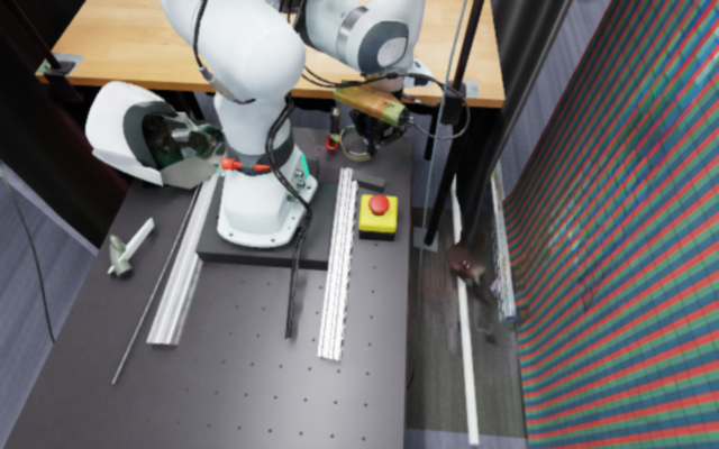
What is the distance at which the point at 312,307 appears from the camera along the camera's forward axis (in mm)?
779

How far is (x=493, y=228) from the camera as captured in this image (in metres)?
1.781

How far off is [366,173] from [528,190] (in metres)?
0.799

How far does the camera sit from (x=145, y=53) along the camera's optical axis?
1121 millimetres

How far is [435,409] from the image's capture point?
1.466 m

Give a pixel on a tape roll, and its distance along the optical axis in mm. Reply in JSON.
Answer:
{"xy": [352, 155], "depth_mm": 924}

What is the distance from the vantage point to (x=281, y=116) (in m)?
0.664

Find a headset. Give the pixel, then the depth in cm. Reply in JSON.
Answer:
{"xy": [133, 155], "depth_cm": 78.1}

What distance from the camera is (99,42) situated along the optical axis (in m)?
1.145

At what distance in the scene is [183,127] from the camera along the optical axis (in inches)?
39.71

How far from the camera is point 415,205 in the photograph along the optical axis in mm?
1903

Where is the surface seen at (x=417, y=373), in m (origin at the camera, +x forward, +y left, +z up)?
(1.528, -0.211, -0.542)

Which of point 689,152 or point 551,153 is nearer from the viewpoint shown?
point 689,152

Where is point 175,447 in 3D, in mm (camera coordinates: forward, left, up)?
(660, 289, -351)

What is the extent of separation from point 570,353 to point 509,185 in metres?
1.036

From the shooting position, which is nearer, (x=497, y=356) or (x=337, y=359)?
(x=337, y=359)

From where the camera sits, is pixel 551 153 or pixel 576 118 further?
pixel 551 153

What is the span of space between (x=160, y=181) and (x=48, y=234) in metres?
1.388

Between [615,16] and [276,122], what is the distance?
0.841 metres
